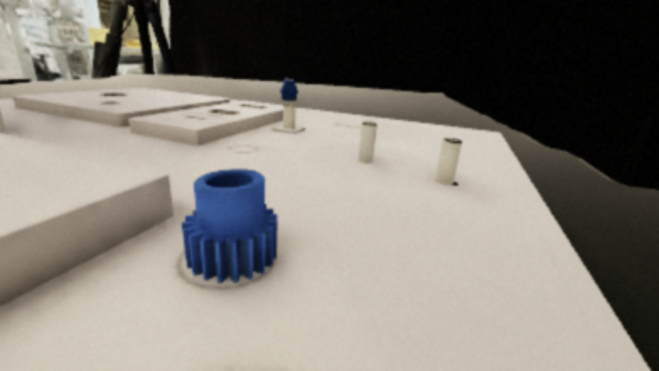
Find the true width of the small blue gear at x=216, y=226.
2.1 cm
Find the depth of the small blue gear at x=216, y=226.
6.9 cm
